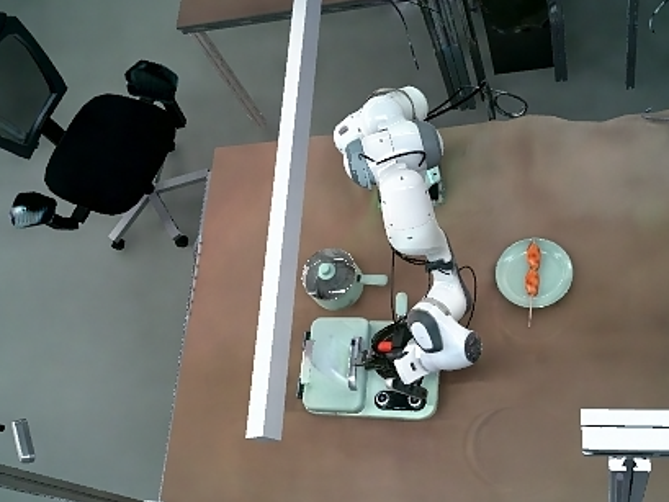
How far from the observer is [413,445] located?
2088 millimetres

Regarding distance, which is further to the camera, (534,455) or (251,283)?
(251,283)

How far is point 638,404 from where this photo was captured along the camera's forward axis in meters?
1.967

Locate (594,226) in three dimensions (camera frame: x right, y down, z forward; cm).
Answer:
(69.7, -6.6, 217.9)

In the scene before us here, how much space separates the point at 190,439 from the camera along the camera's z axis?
228.1 cm

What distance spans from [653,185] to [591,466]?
2.516 ft

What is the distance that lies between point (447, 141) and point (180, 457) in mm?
1203

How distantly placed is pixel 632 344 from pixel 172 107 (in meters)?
1.959

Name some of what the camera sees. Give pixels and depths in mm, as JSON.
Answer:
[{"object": "office chair", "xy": [2, 77], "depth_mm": 3026}, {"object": "clear pot lid", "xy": [337, 268], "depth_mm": 2232}, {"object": "light green cooking pot", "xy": [354, 290], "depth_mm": 2248}, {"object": "light green plate", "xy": [558, 285], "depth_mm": 2136}]

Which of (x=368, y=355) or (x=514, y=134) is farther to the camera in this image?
(x=514, y=134)

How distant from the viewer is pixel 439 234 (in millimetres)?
1776

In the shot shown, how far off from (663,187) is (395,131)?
33.69 inches

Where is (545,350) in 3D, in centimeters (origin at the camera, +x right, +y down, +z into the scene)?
(54.1, 25.6, 208.5)

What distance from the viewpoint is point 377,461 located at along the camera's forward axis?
2098mm

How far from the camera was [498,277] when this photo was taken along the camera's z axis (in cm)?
217.8

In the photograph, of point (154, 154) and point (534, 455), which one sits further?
point (154, 154)

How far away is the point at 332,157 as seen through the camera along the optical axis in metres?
2.519

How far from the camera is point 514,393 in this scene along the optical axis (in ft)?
6.776
